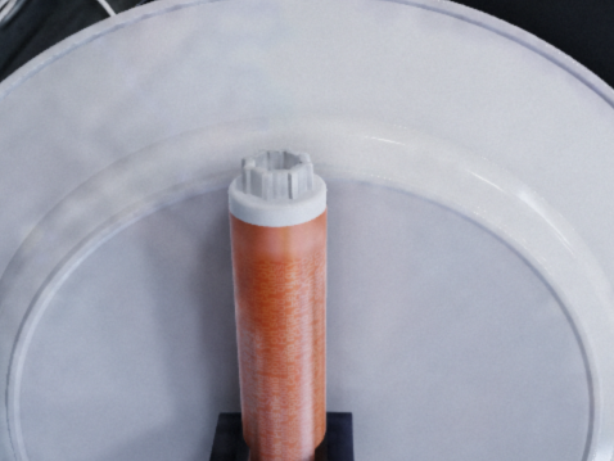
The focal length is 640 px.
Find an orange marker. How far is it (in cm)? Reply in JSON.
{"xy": [284, 188], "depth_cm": 9.8}
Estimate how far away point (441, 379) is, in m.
0.13
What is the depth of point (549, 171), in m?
0.12
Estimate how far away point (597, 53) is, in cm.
12.1
